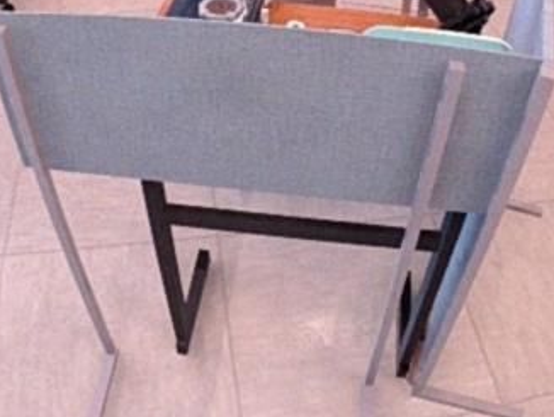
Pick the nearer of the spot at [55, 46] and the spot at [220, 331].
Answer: The spot at [55, 46]
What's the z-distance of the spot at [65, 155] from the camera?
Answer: 37.8 inches
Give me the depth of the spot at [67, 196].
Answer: 70.1 inches
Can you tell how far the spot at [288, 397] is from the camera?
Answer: 54.7 inches
